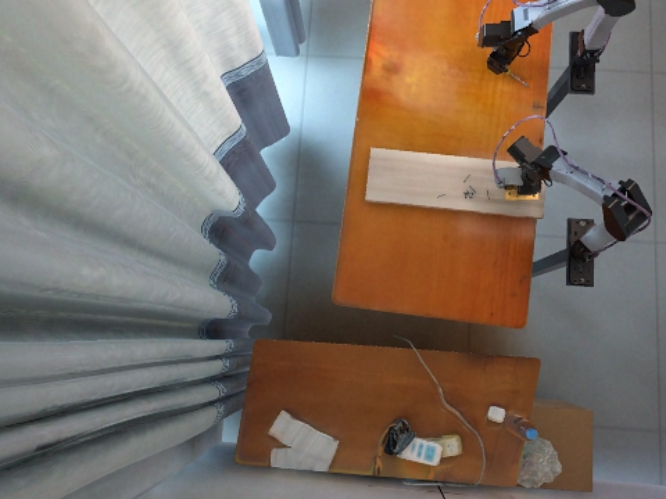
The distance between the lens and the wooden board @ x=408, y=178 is 6ft.
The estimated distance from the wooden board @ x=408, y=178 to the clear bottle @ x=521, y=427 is 3ft.
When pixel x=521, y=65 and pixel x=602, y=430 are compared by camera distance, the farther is pixel x=602, y=430.
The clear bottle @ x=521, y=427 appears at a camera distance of 6ft.
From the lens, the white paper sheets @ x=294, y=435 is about 6ft away.
